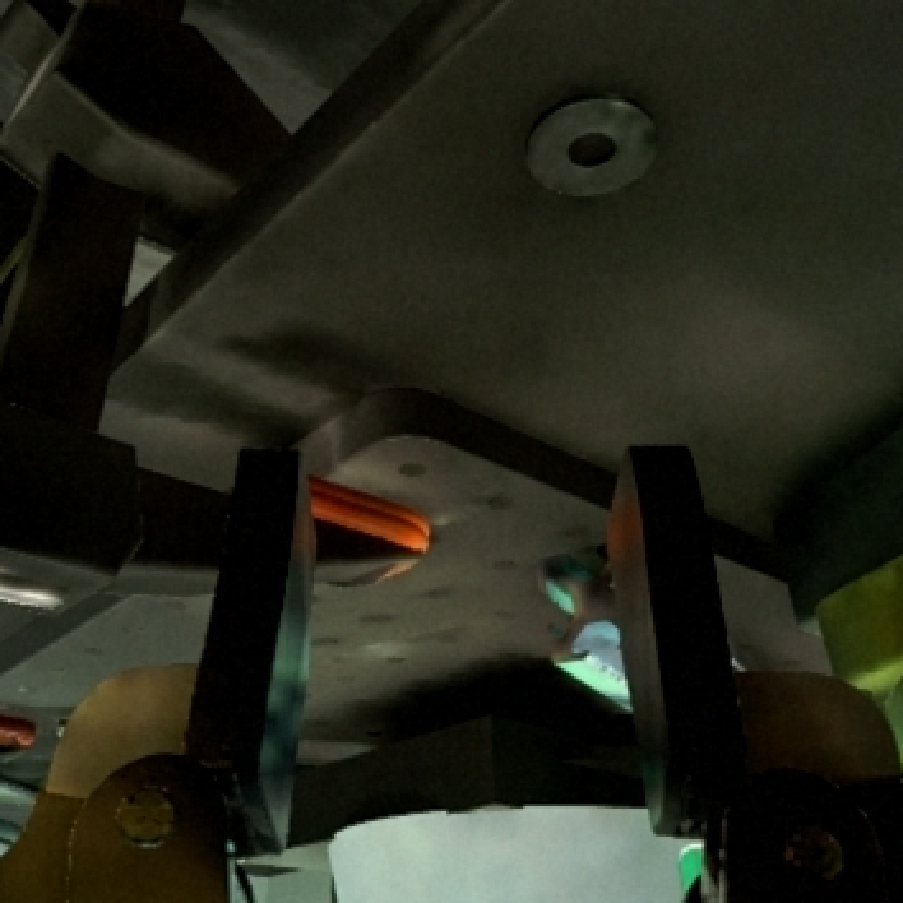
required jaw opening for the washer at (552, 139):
20 mm
